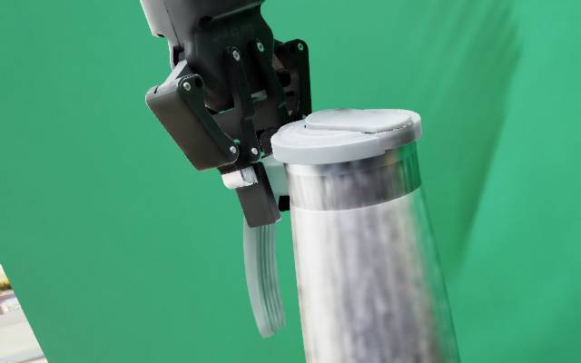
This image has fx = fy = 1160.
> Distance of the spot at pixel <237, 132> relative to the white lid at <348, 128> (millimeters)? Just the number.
73
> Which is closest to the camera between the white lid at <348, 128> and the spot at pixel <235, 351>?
white lid at <348, 128>
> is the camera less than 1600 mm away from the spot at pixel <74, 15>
Yep.
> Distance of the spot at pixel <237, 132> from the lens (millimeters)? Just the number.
679
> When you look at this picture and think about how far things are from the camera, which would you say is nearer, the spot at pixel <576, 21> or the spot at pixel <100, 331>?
spot at pixel <576, 21>
